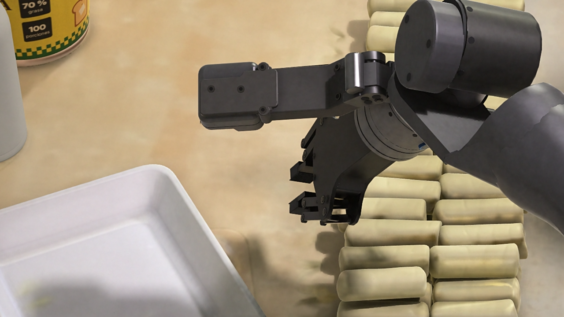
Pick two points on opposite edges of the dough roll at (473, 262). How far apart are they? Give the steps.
Real size ≈ 2.4 cm
Edges: (473, 245), (474, 277)
Size in pixels = √((474 − 473)² + (277 − 245)²) = 32 px
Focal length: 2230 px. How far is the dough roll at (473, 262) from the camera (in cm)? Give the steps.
Distance from the camera = focal length × real size ÷ size in pixels = 2230 × 2.4 ÷ 32 = 167.2 cm
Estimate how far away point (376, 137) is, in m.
1.481
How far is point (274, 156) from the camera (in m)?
1.804
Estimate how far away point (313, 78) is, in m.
1.465
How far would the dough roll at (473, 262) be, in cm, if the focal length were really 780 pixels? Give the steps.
Distance from the camera = focal length × real size ÷ size in pixels = 780 × 2.4 ÷ 32 = 58.5 cm
